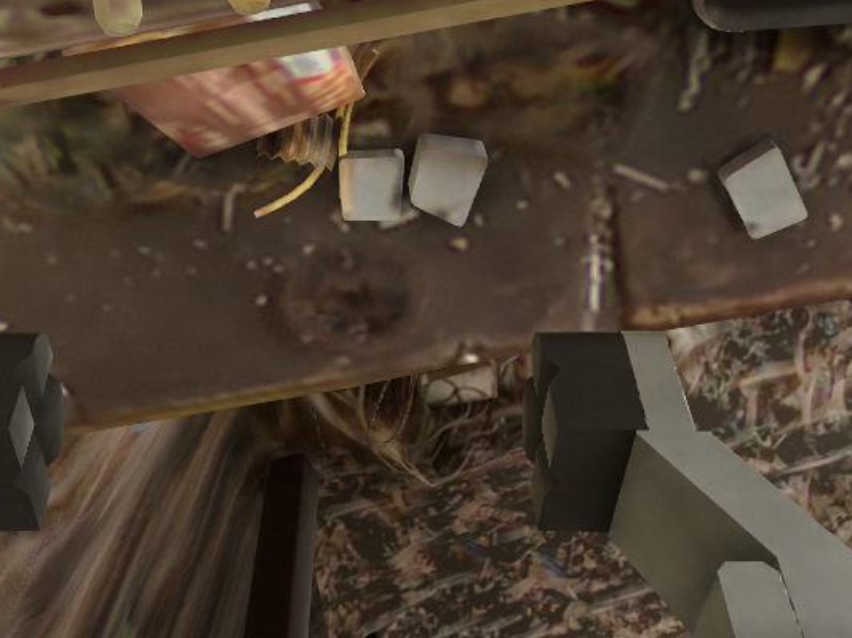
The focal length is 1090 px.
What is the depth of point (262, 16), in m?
0.206
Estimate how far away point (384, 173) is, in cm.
29.1
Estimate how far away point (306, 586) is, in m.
0.787
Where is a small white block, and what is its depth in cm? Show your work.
Position in the image: (462, 167)
Edge pixels: (430, 212), (458, 137)
Apparent size = √((458 − 430)² + (212 − 137)²) = 80 px
Physical size ≈ 2.1 cm
Distance from the camera = focal length × physical size ÷ apparent size = 1090 × 2.1 ÷ 80 = 28.6 cm
